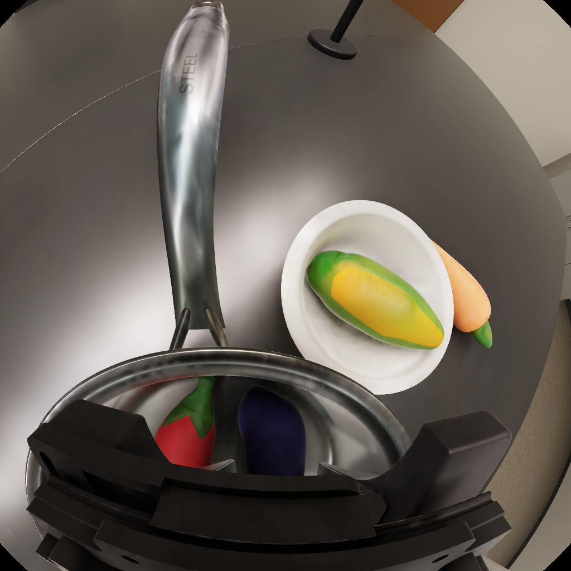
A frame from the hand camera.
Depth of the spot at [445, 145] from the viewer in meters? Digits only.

0.268

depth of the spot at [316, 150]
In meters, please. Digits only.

0.204

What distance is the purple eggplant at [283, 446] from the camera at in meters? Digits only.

0.120

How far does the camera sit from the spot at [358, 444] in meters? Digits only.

0.128

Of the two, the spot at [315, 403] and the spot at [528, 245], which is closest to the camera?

spot at [315, 403]

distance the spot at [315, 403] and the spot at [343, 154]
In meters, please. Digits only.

0.202

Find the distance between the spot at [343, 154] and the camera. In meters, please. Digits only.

0.211

